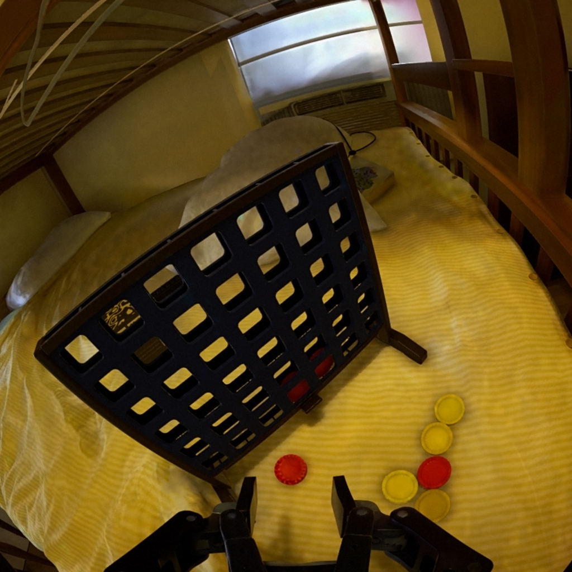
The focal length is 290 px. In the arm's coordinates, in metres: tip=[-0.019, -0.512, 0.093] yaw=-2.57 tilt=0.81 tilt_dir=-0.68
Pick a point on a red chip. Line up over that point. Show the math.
Red chip: pixel (292, 473)
Where the gripper would land: (326, 505)
Error right in the image ≈ -0.031 m
Error up in the image ≈ 0.035 m
Image right, in the arm's axes = (cos(yaw), sin(yaw)) = (cos(-2.57), sin(-2.57)) = (-0.841, -0.541)
Image up, in the arm's axes = (-sin(yaw), cos(yaw)) = (0.541, -0.841)
Move = error right × image right + error up × image up = -0.031 × (-0.841, -0.541) + 0.035 × (0.541, -0.841) = (0.045, -0.013) m
Goal = tip + move = (-0.019, -0.512) + (0.045, -0.013) = (0.026, -0.525) m
Length of the move = √(0.045² + (-0.013)²) = 0.047 m
Already lined up (within 0.02 m)? 0.047 ≥ 0.02, so no
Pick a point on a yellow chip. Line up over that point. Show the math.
Yellow chip: pixel (434, 437)
Where the gripper would land: (326, 505)
Error right in the image ≈ 0.109 m
Error up in the image ≈ 0.048 m
Image right, in the arm's axes = (cos(yaw), sin(yaw)) = (cos(-2.57), sin(-2.57)) = (-0.841, -0.541)
Image up, in the arm's axes = (-sin(yaw), cos(yaw)) = (0.541, -0.841)
Move = error right × image right + error up × image up = 0.109 × (-0.841, -0.541) + 0.048 × (0.541, -0.841) = (-0.066, -0.099) m
Goal = tip + move = (-0.019, -0.512) + (-0.066, -0.099) = (-0.085, -0.611) m
Length of the move = √((-0.066)² + (-0.099)²) = 0.119 m
Already lined up (within 0.02 m)? 0.119 ≥ 0.02, so no
